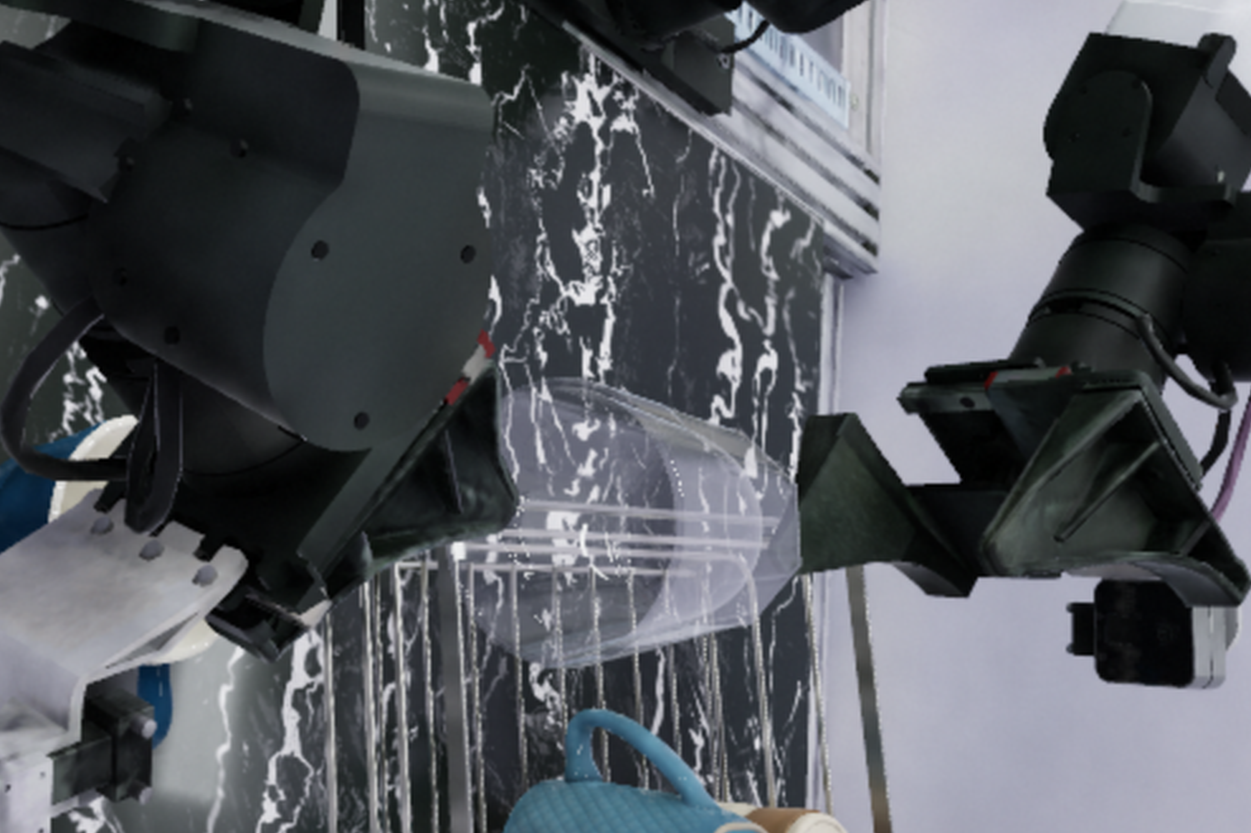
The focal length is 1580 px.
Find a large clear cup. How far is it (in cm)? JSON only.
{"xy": [588, 522], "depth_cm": 52.3}
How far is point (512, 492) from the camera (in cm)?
48.5
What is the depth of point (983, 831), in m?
0.93
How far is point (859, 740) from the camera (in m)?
1.01
